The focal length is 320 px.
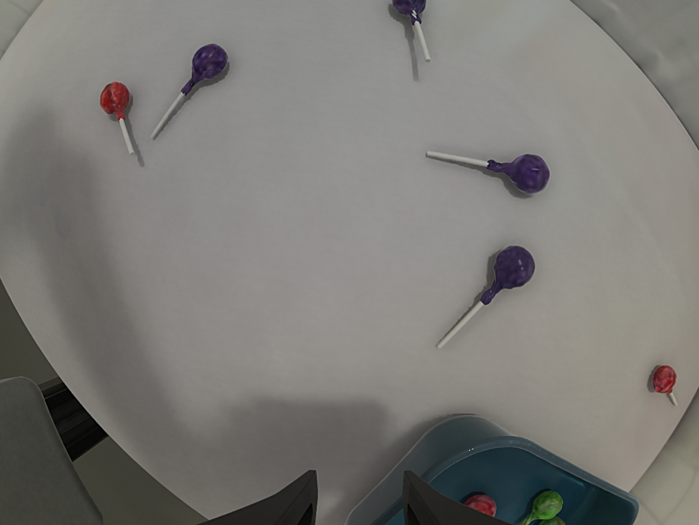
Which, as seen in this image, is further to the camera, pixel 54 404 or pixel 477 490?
pixel 54 404

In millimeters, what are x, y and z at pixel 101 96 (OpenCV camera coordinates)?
(-196, -130, 178)

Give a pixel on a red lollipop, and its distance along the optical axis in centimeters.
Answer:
(117, 97), 18.2 centimeters

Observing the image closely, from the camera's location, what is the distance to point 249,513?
0.203 ft

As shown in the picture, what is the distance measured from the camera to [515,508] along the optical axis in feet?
0.640

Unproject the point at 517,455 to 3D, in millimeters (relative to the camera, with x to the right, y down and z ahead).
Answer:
(128, 149, 195)

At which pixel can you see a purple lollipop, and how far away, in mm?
(527,170), 173 mm

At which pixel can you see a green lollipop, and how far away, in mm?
(550, 505), 173 mm

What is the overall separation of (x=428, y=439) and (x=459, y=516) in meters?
0.131

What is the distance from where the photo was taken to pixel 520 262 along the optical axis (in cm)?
17.2

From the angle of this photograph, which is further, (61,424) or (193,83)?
(61,424)

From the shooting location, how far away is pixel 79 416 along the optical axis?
29.2 cm

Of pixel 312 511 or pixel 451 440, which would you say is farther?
pixel 451 440

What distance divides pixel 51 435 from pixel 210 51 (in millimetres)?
336

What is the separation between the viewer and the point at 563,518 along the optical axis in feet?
0.636

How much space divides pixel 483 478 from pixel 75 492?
35.2 centimetres

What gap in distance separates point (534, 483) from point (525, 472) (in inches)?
0.81

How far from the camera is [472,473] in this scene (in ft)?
0.642

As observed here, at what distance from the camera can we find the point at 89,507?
6.52 inches

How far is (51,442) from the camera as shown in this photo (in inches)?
6.45
